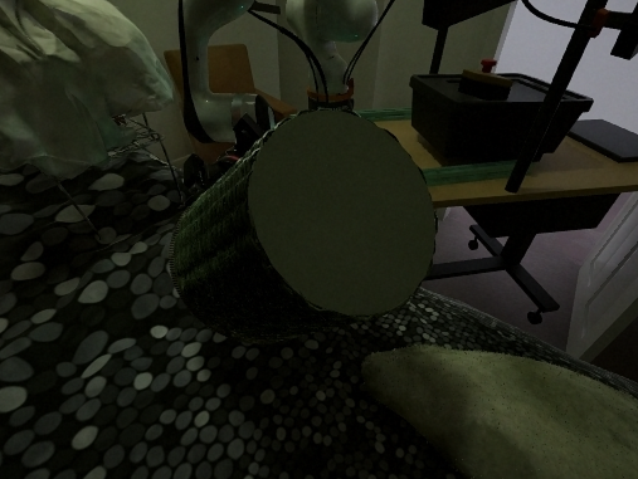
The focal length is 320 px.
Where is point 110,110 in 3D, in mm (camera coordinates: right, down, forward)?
(-411, -254, 649)

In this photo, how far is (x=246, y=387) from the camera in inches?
17.78

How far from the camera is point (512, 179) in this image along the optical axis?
2.812 ft

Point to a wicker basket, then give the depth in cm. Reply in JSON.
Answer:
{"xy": [324, 196], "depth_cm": 27.1}

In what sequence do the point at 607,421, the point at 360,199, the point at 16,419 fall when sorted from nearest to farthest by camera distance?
the point at 360,199, the point at 607,421, the point at 16,419

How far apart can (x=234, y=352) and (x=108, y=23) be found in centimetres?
60.1

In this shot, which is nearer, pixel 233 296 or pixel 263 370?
pixel 233 296

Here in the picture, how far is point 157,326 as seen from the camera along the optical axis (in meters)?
0.562

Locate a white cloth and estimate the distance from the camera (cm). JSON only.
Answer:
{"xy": [37, 73], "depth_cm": 51.7}

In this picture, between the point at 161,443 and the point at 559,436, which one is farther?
the point at 161,443

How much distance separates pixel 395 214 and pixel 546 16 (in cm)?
32.7

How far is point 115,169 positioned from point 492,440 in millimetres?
1094

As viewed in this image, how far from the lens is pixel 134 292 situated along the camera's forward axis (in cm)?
60.7

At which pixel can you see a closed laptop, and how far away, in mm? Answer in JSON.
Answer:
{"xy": [621, 152], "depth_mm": 1034}

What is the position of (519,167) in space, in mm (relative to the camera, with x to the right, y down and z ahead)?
(528, -187, 834)

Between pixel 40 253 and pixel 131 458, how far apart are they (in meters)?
0.529

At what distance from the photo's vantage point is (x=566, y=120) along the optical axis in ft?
2.956

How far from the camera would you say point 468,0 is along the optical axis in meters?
0.358

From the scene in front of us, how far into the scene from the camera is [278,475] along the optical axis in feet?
1.217

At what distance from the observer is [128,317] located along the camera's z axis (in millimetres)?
567
